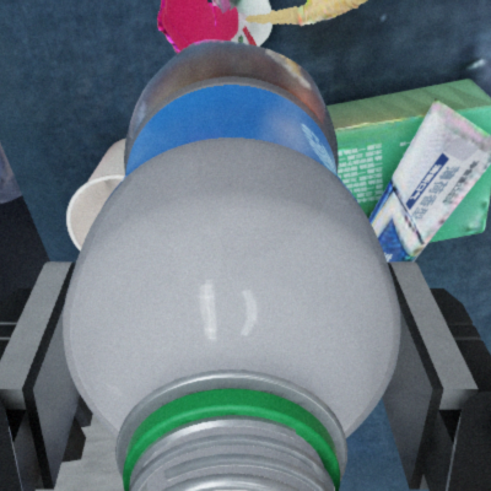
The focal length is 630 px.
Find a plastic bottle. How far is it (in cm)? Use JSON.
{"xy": [237, 375], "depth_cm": 8.1}
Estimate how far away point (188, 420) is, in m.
0.079
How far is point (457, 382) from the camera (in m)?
0.092
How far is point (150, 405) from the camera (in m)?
0.084
